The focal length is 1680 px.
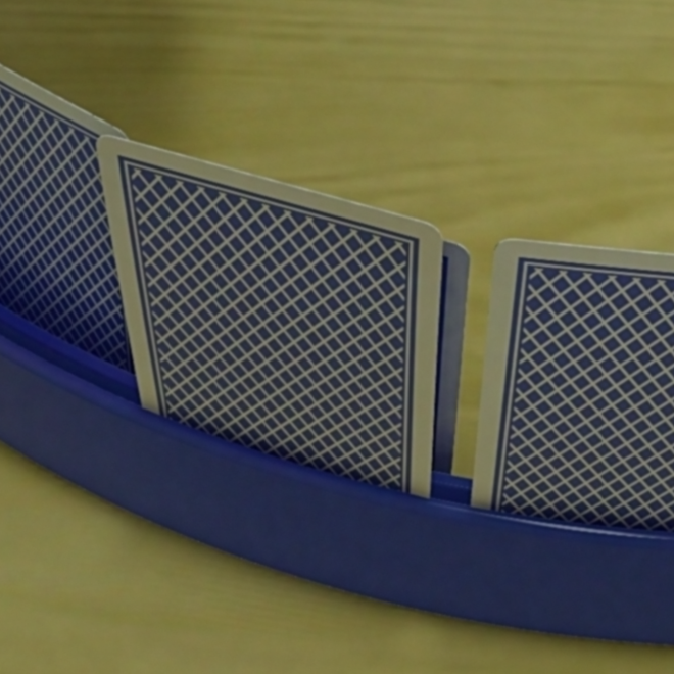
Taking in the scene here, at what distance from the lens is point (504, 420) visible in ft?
1.01

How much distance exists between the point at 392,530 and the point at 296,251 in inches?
2.95

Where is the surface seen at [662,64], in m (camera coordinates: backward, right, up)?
(-0.470, 0.091, 0.076)

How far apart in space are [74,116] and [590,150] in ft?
0.55

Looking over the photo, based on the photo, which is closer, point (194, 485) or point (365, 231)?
point (365, 231)

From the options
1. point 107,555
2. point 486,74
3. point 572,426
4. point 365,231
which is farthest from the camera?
point 486,74

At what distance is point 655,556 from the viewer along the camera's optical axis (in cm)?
32.9

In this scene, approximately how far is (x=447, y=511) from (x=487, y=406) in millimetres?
34

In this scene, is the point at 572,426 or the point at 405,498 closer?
the point at 572,426

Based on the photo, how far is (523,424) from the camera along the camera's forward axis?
0.31m

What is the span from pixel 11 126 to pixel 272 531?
0.327ft

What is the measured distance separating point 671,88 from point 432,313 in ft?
0.66

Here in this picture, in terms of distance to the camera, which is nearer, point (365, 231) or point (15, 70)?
point (365, 231)

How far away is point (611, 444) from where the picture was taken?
0.31 meters

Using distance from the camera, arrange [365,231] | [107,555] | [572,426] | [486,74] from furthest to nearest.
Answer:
[486,74], [107,555], [572,426], [365,231]

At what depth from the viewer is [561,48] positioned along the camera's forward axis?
1.559 feet

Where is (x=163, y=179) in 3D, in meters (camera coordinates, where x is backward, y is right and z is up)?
(-0.290, -0.030, 0.027)

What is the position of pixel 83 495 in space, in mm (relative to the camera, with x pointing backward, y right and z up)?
(-378, -57, -36)

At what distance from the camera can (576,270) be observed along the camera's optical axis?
27.4 centimetres

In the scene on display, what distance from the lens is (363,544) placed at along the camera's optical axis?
1.136 feet

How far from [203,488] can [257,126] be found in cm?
13.5

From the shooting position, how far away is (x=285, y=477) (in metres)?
0.34

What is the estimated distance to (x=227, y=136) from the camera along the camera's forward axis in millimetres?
453
